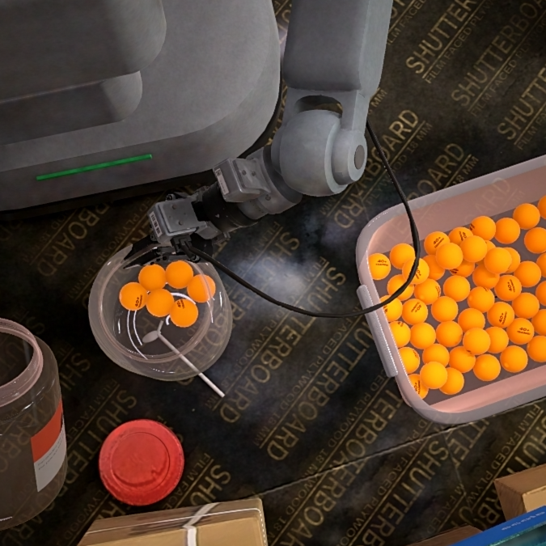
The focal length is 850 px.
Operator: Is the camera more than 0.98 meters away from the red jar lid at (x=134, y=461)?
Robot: yep
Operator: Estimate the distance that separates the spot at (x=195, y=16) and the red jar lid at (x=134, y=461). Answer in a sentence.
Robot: The real-world distance between the spot at (x=195, y=16) and the red jar lid at (x=134, y=461) is approximately 0.656 meters.
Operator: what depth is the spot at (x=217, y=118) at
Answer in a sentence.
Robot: The spot at (x=217, y=118) appears at a camera distance of 1.154 meters.
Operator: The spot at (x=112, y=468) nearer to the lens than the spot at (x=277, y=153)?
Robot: nope
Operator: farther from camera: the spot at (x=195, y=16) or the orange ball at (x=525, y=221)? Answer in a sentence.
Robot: Of the spot at (x=195, y=16) and the orange ball at (x=525, y=221), the one with the larger depth is the orange ball at (x=525, y=221).
